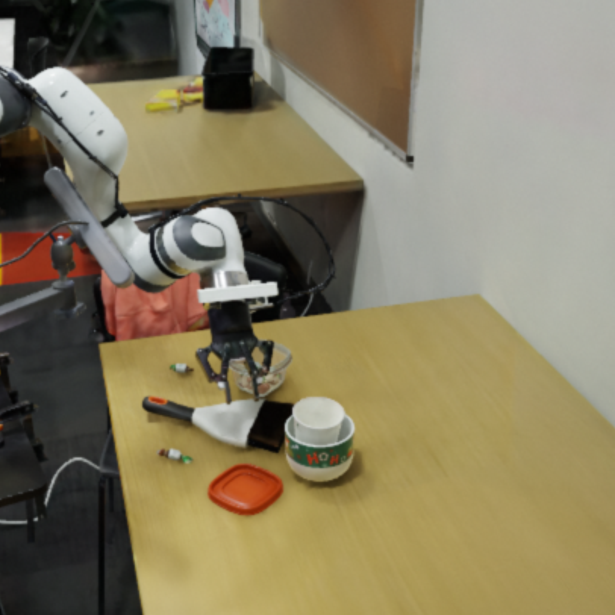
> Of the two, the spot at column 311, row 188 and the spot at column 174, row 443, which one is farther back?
The spot at column 311, row 188
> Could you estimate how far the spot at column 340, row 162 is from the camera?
3.18 m
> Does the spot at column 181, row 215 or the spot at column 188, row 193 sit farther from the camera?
The spot at column 188, row 193
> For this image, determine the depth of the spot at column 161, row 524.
1.54 m
